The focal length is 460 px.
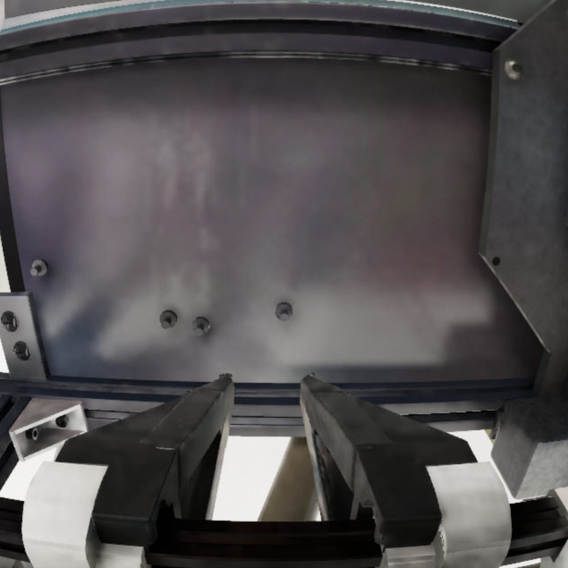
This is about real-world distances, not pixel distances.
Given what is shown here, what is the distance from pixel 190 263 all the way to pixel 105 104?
0.082m

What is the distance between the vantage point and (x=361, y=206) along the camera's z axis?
19.9cm

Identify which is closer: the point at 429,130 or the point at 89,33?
the point at 89,33

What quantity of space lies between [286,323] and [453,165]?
10.6 cm

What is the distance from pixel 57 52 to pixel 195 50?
0.185 ft

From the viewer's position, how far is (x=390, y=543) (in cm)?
7.1

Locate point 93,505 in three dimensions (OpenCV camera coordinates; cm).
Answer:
(-3.4, 3.9, 7.1)

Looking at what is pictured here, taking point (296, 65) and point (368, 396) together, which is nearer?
point (296, 65)

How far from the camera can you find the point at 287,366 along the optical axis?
0.740ft

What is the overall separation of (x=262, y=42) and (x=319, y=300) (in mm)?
116

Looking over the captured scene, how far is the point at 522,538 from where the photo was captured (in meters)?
0.074

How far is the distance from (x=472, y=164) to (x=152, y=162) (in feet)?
0.464

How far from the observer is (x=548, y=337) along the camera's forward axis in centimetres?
19.4

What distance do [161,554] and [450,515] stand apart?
0.172ft

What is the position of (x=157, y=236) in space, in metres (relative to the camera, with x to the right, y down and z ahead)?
(-0.056, -0.022, 0.201)

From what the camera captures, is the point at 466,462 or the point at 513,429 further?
the point at 513,429

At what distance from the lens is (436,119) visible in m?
0.186

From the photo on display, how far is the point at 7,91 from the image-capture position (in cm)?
17.3

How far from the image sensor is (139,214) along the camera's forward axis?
197 mm

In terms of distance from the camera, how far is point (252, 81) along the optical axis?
0.179 m

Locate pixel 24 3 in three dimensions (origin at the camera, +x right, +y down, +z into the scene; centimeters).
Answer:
(-11.4, -12.9, 15.8)

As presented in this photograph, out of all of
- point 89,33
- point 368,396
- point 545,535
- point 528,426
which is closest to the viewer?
point 545,535

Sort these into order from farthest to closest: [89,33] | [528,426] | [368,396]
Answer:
[368,396]
[528,426]
[89,33]
